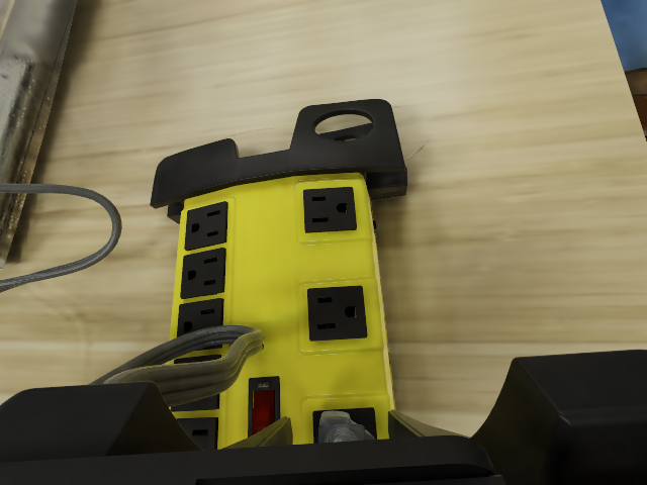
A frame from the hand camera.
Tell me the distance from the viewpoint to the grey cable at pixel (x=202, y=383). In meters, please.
0.095 m
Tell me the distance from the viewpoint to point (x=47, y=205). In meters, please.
0.308 m
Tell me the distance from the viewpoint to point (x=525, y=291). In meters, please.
0.209 m
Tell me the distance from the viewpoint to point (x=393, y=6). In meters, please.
0.304 m
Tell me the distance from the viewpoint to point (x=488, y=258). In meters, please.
0.220 m
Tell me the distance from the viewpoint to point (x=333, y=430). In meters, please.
0.131 m
